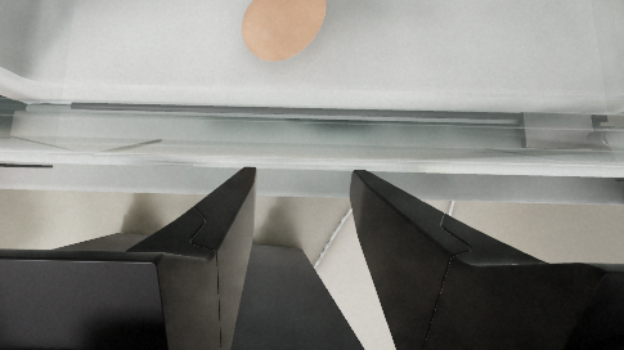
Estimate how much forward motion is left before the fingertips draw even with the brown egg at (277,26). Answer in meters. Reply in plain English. In the gripper's forward direction, the gap from the tips to the brown egg at (277,26) measures 0.100 m.
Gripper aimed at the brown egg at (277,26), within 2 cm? Nope.
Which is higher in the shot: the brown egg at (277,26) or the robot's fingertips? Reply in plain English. In the shot, the brown egg at (277,26) appears higher than the robot's fingertips.
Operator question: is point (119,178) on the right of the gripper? Nope.
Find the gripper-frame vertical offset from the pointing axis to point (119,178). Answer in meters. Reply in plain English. The up/down offset of point (119,178) from the tool axis, in the gripper frame, is 0.073 m down.
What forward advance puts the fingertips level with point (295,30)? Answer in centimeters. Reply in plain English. Along the tool axis, point (295,30) sits beyond the tool tip by 10.3 cm.
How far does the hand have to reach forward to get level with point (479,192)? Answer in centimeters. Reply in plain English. The approach-axis offset between the TCP and point (479,192) is 12.9 cm.
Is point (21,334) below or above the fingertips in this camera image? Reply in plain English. Point (21,334) appears below the fingertips in the camera image.
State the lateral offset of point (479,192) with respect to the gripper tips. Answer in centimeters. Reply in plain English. The left-right offset of point (479,192) with respect to the end effector is 15.4 cm to the right.
